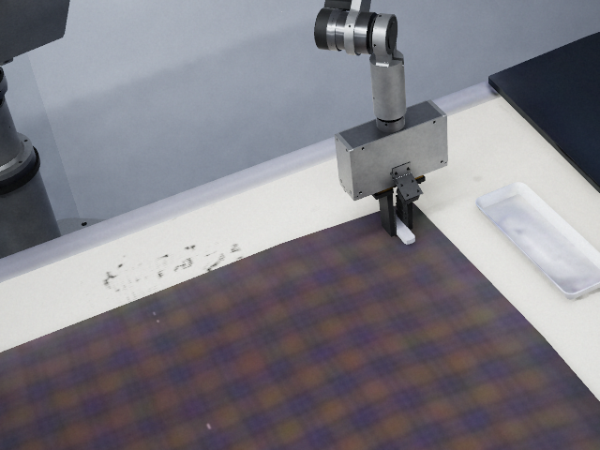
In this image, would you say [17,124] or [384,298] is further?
[17,124]

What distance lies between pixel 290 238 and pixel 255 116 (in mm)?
1330

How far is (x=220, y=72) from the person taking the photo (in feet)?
8.884

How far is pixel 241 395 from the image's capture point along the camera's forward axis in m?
1.322

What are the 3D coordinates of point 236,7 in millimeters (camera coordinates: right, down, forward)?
(-152, -522, 2622)

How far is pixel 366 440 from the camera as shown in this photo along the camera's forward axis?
4.102 ft

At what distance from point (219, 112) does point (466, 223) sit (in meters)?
1.357

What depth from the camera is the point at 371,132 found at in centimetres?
139.5

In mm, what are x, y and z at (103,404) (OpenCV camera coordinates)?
(-241, 220, 1335)

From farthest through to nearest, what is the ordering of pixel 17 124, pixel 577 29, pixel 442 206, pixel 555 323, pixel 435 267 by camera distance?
pixel 577 29, pixel 17 124, pixel 442 206, pixel 435 267, pixel 555 323

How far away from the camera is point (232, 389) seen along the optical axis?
1330 millimetres

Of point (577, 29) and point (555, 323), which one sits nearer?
point (555, 323)

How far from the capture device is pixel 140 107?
2665 mm

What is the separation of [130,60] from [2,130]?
2.722ft

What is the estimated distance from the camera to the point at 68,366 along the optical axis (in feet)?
4.563

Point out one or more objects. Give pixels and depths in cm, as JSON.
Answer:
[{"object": "shallow rectangular tray", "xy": [504, 210], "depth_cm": 153.0}]

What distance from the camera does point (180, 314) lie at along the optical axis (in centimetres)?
143.9

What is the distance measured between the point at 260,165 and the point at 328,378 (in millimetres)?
456
